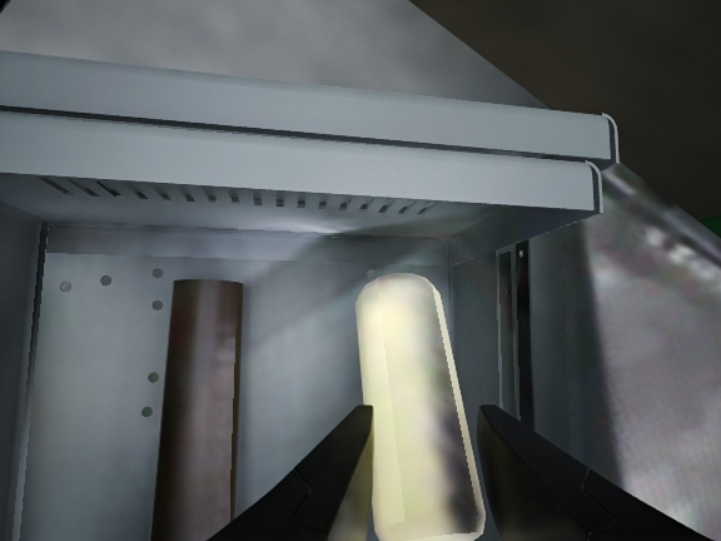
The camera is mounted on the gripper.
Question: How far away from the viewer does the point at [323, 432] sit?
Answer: roughly 19.6cm

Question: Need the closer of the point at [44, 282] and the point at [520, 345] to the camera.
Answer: the point at [520, 345]

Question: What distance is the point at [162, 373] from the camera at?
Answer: roughly 18.9cm

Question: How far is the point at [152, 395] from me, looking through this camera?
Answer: roughly 18.8cm

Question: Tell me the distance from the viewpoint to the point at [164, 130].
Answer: roughly 9.5cm

